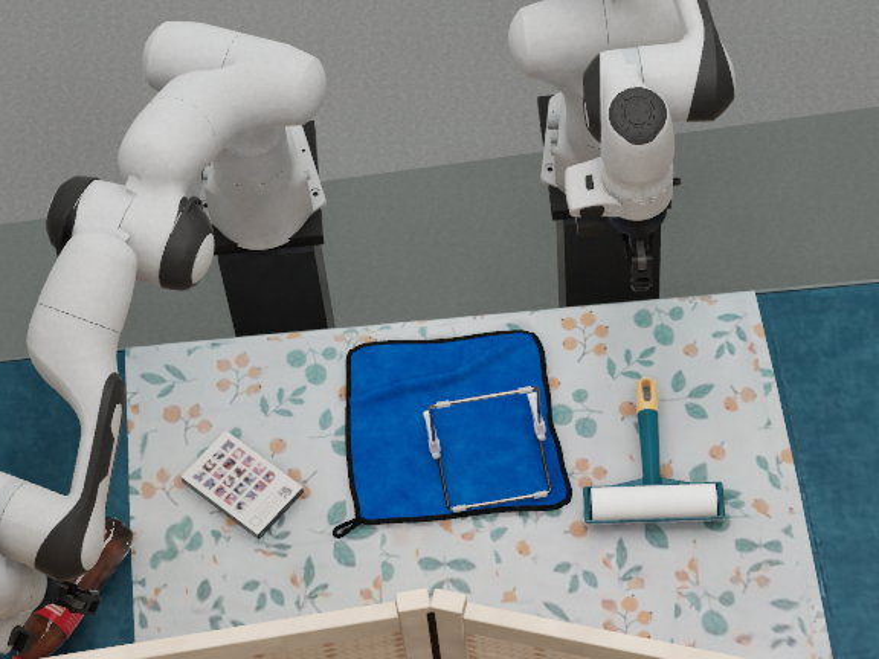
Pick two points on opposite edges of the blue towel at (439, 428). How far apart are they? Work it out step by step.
Real size ≈ 28.7 cm
Edges: (345, 441), (552, 414)
Size in the image = sqrt((552 - 345)^2 + (441 - 414)^2) = 209 px
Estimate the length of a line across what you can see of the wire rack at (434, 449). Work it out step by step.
Real size ≈ 15.1 cm
Edges: (435, 459), (544, 440)
Size in the image = sqrt((544 - 435)^2 + (459 - 440)^2) = 111 px
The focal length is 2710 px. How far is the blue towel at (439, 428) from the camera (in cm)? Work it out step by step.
Distance from the camera = focal length * real size / size in the image = 2710 * 28.7 / 209 = 372.1 cm
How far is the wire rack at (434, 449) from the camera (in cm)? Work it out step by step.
Distance from the camera = focal length * real size / size in the image = 2710 * 15.1 / 111 = 368.7 cm
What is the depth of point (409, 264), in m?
4.735
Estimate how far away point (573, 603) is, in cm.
358.7
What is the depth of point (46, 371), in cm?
332.6
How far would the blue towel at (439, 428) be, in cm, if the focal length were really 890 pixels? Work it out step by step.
Distance from the camera = focal length * real size / size in the image = 890 * 28.7 / 209 = 122.2 cm
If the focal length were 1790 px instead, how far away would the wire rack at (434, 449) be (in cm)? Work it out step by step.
Distance from the camera = focal length * real size / size in the image = 1790 * 15.1 / 111 = 243.5 cm
